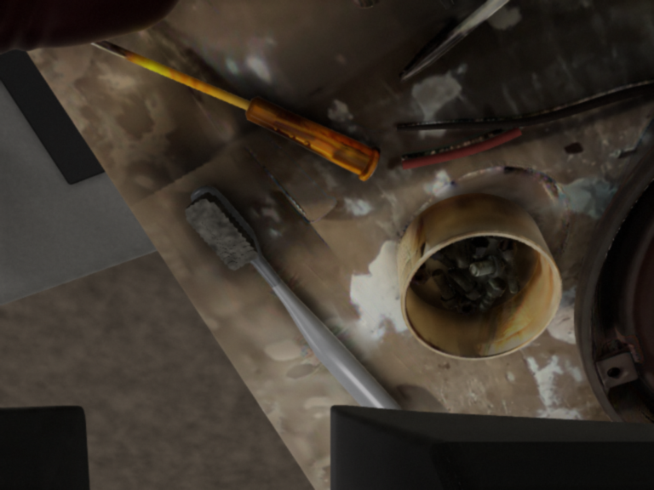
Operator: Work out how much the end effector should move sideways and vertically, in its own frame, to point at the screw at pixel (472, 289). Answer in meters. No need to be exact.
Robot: It's 0.07 m to the right and 0.03 m down.
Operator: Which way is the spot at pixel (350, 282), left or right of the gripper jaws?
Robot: Confirmed: right.
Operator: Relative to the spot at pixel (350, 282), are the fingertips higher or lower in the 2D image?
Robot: The fingertips are lower in the 2D image.
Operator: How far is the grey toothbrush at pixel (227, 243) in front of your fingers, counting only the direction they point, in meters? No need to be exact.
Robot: About 0.20 m.
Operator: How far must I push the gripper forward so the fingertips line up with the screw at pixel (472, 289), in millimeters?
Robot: 216 mm forward.
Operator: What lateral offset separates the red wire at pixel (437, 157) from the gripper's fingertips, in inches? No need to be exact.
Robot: Looks like 2 in to the right.
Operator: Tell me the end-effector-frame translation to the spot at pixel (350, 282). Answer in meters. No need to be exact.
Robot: In the end effector's own frame, reaching the spot at pixel (350, 282) takes a move of 0.02 m to the right, 0.03 m down and 0.23 m forward.
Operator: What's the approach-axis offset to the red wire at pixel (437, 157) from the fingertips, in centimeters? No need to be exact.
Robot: 20 cm ahead.
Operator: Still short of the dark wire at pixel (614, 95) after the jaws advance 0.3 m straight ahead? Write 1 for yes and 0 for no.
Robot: 0
